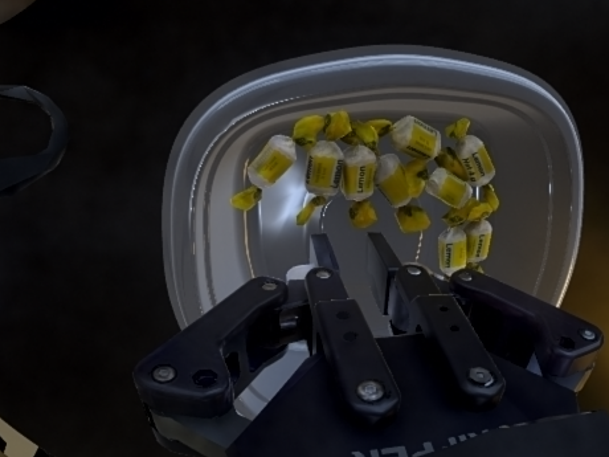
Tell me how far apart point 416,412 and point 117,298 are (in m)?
0.179

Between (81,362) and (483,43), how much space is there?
0.306 metres

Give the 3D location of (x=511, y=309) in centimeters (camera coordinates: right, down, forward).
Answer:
(6.5, 2.6, 10.4)

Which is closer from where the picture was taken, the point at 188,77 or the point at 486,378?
the point at 486,378

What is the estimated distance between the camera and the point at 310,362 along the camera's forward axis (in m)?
0.091

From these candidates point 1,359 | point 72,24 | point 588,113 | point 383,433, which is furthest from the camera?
point 1,359

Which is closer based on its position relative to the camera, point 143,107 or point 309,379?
point 309,379

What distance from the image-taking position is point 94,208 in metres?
0.173

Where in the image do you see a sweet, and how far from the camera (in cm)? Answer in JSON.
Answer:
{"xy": [360, 212], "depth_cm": 17.0}

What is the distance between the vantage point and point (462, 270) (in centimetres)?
12.5

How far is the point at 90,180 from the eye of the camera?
6.58 inches

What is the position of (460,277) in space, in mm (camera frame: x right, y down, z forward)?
(53, 17, 120)

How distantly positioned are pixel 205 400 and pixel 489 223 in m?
0.162

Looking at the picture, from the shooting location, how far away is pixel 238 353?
100 mm

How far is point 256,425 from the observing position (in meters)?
0.069

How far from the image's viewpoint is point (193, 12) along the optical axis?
141mm

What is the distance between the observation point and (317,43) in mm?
151

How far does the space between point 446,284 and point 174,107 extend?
13.7 centimetres
